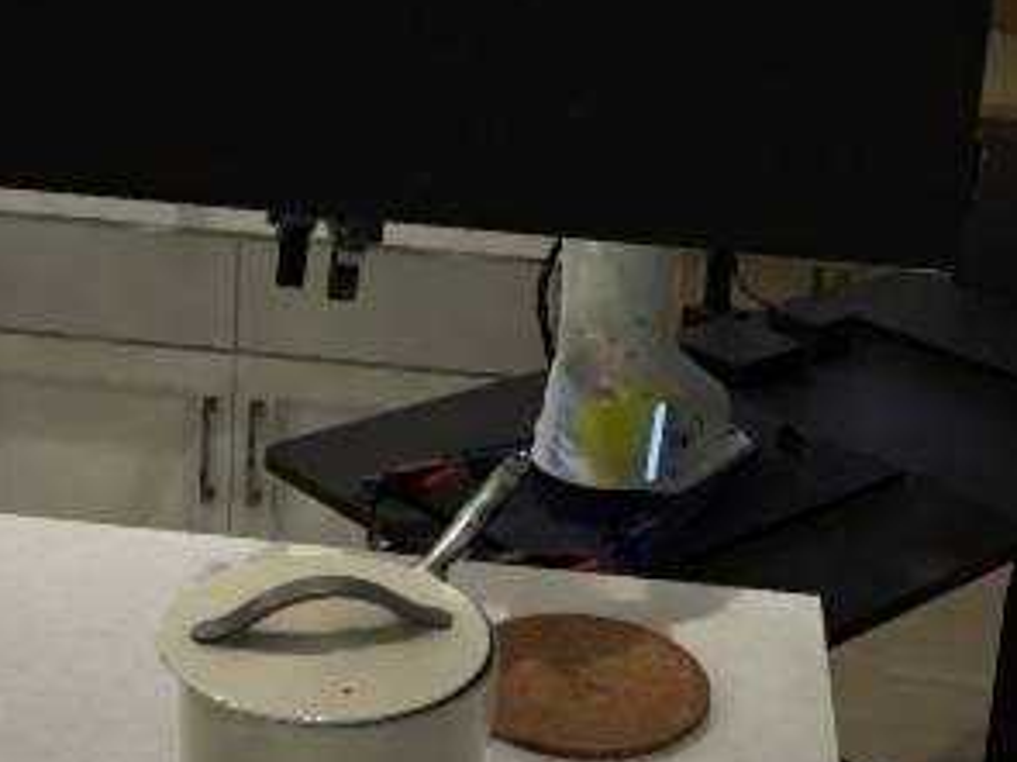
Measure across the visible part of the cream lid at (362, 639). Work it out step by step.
Real size ~ 20.2 cm
Endpoints: (155, 639), (489, 639)
Size in the image = 489 - 155 = 334 px
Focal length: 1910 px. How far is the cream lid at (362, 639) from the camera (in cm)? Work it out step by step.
Depth = focal length * real size / size in the image = 1910 * 20.2 / 334 = 115.5 cm
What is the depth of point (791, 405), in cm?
214.6
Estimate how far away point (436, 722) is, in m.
1.101
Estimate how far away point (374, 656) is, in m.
1.145
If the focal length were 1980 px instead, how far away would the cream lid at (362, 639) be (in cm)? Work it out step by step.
Depth = focal length * real size / size in the image = 1980 * 20.2 / 334 = 119.7 cm
